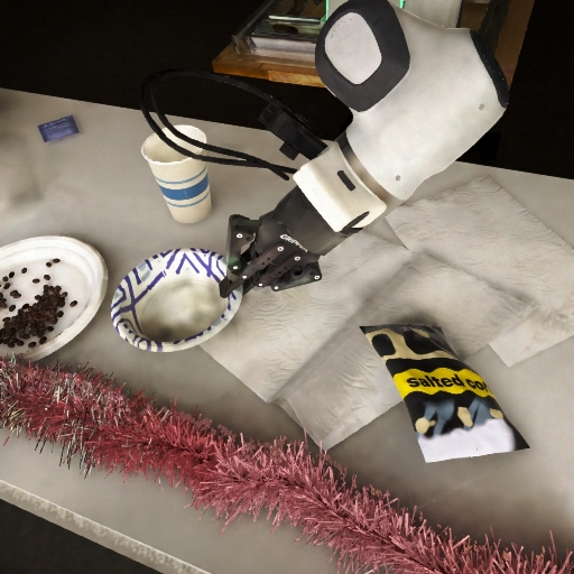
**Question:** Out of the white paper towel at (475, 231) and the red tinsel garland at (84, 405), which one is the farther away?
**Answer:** The white paper towel

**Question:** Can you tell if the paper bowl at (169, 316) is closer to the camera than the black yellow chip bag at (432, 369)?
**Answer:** No

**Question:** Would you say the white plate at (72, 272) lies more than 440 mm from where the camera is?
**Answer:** Yes

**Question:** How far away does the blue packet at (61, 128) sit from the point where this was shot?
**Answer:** About 986 mm

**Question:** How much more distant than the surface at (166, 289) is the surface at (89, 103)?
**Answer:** About 384 mm

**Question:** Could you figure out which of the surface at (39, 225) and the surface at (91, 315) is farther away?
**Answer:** The surface at (39, 225)

